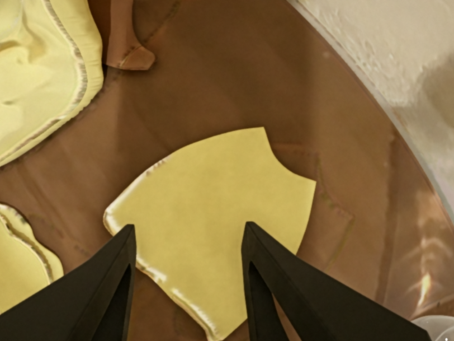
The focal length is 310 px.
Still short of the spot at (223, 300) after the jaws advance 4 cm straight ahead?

No

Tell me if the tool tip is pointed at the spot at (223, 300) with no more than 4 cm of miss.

No

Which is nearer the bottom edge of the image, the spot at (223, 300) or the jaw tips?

The spot at (223, 300)

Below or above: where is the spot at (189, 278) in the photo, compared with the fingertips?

Below

